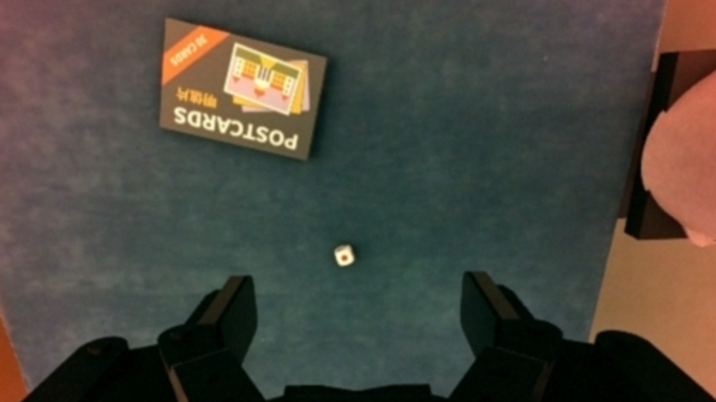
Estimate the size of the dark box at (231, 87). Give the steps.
Real span: about 14.6 cm
Edges: (162, 72), (318, 108)
Span in the image = sqrt((318 - 162)^2 + (108 - 72)^2) = 160 px
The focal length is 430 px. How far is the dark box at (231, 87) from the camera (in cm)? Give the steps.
Distance = focal length * real span / span in the image = 430 * 14.6 / 160 = 39.2 cm
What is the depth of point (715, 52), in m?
0.367
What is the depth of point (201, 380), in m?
0.085
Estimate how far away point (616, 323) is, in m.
1.301
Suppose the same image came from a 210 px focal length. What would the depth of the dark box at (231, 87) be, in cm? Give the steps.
Distance = focal length * real span / span in the image = 210 * 14.6 / 160 = 19.2 cm
